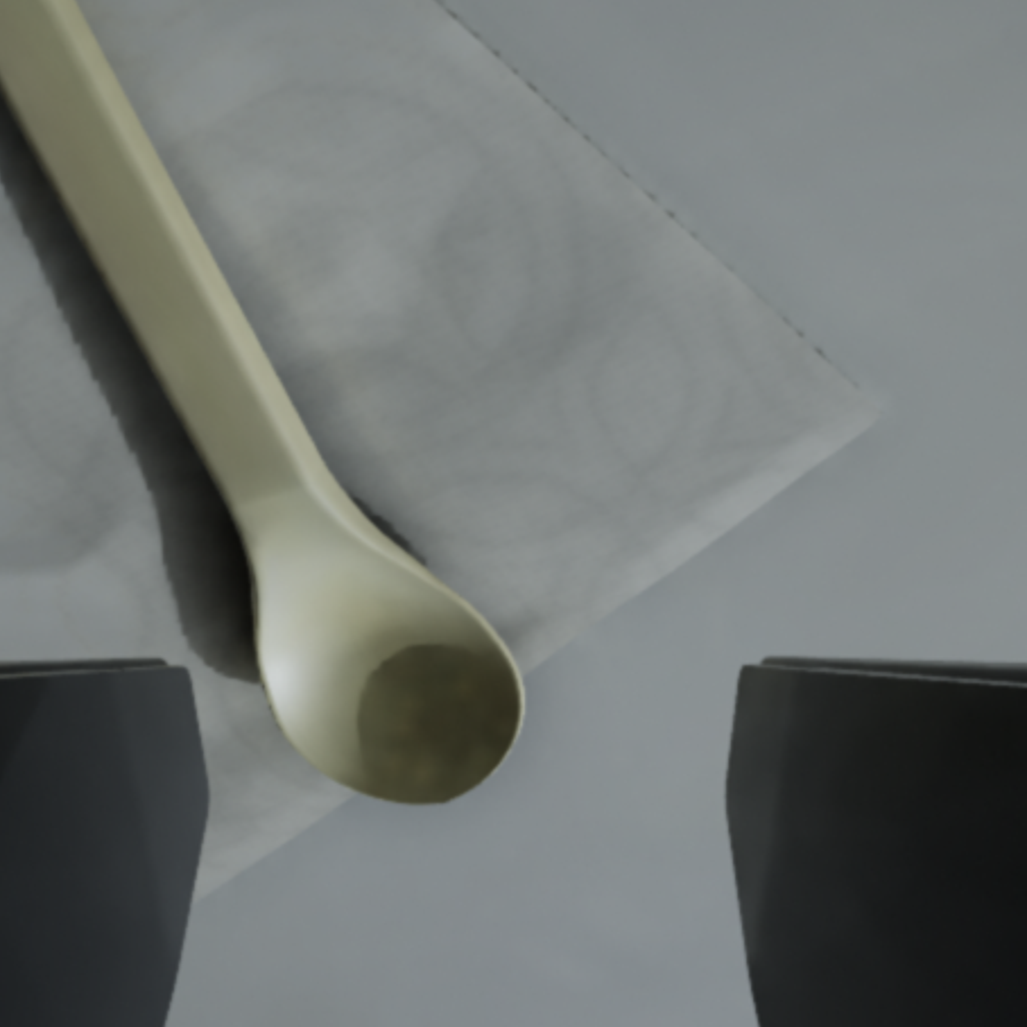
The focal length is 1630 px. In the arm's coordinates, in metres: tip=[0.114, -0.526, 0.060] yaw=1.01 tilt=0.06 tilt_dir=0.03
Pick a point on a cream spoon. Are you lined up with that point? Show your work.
Cream spoon: pixel (324, 632)
Spot straight below the gripper: (450, 19)
Offset right in the picture ~ -0.019 m
Offset up in the picture ~ -0.088 m
Picture right, in the arm's axes = (cos(yaw), sin(yaw)) = (cos(1.01), sin(1.01)) = (0.532, 0.847)
Picture up, in the arm's axes = (-sin(yaw), cos(yaw)) = (-0.847, 0.532)
Move = offset right * picture right + offset up * picture up = -0.019 * (0.532, 0.847) + (-0.088) * (-0.847, 0.532) = (0.064, -0.063) m
Target = tip + move = (0.114, -0.526) + (0.064, -0.063) = (0.178, -0.589) m
Distance to move = sqrt(0.064**2 + (-0.063)**2) = 0.090 m
Lined up (within 0.02 m)? 0.090 >= 0.02, so no
